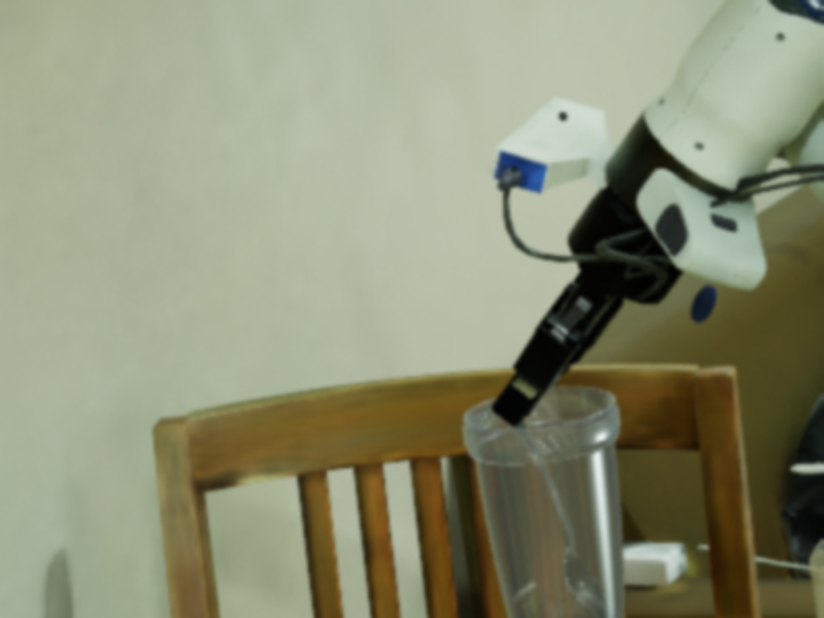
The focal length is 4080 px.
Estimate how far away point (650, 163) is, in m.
2.563
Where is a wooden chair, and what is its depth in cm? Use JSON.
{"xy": [327, 421], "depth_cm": 327.0}
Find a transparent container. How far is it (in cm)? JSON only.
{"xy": [567, 585], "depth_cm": 267.9}
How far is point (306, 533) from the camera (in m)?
3.288
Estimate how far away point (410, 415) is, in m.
3.258
